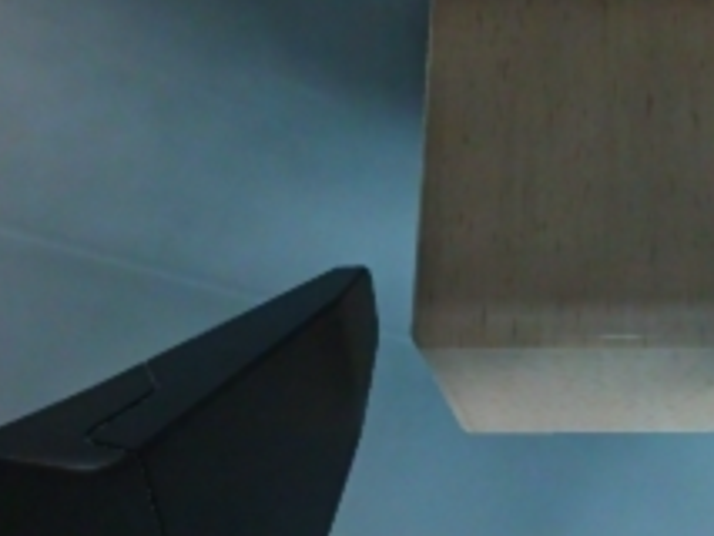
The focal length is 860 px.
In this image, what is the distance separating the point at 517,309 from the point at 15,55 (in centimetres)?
8.1

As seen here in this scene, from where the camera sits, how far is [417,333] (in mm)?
84

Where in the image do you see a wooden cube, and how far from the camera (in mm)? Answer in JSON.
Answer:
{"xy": [682, 169], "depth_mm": 84}

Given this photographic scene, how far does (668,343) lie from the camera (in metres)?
0.078

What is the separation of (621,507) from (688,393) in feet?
0.429

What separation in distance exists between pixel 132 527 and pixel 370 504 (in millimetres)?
116

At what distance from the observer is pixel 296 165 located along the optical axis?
0.149 metres

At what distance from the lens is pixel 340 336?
97mm

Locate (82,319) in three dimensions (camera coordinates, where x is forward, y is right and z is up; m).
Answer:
(0.145, -0.040, -0.008)

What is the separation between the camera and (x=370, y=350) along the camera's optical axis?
4.29 inches

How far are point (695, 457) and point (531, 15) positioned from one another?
0.167 metres

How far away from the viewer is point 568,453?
20.3 centimetres

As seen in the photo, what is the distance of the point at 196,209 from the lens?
0.493 ft

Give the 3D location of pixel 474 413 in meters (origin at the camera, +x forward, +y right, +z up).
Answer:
(0.110, 0.016, -0.019)

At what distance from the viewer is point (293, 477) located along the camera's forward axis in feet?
0.285
